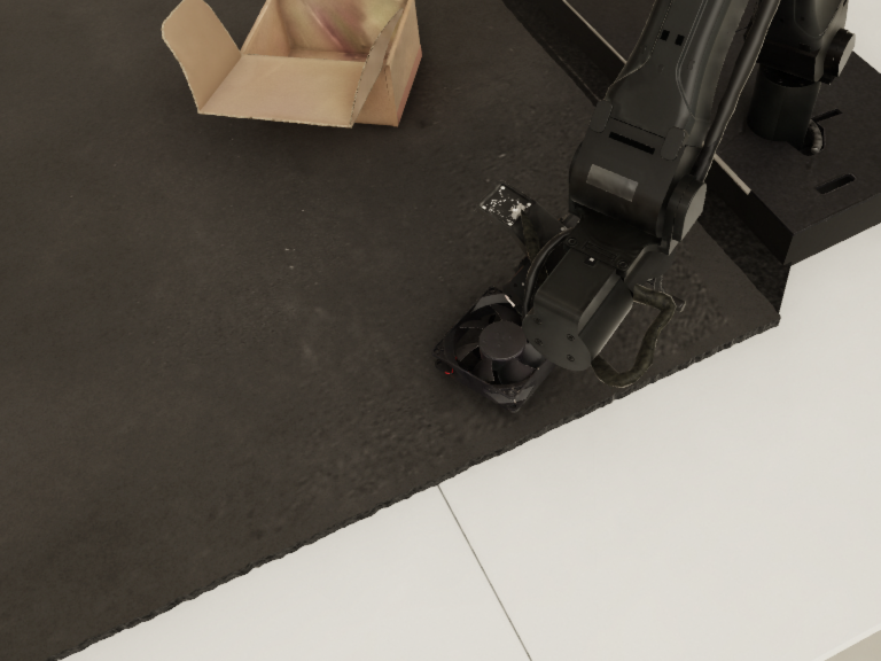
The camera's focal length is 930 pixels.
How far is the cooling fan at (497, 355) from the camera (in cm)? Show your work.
Real size ~ 9.8 cm
Edge pixels: (458, 319), (535, 390)
Size in pixels = sqrt((535 - 458)**2 + (390 - 319)**2) = 105 px
Depth = focal length * real size / size in pixels = 930 * 9.8 / 105 = 86.8 cm
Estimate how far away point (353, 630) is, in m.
0.74
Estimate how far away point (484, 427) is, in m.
0.82
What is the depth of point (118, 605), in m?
0.76
